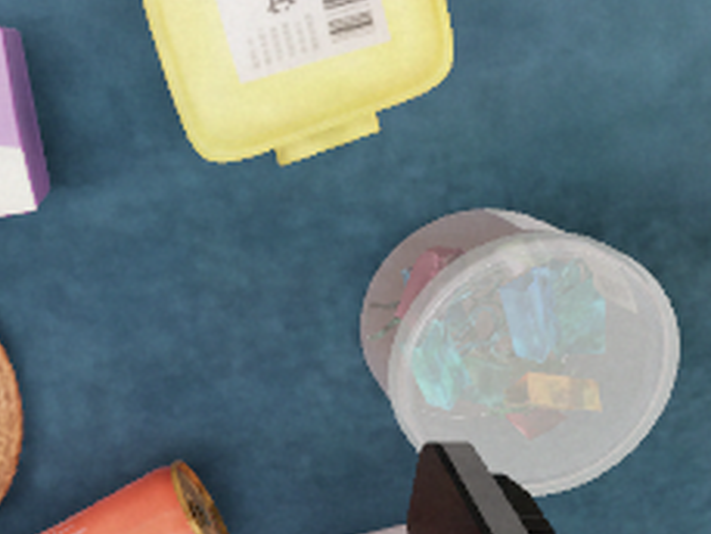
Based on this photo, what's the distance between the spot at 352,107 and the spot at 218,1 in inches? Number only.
2.1
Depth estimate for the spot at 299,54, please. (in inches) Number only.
11.2
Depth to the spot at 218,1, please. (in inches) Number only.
10.8
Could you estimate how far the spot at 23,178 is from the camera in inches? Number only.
11.8
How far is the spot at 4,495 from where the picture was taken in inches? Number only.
14.6
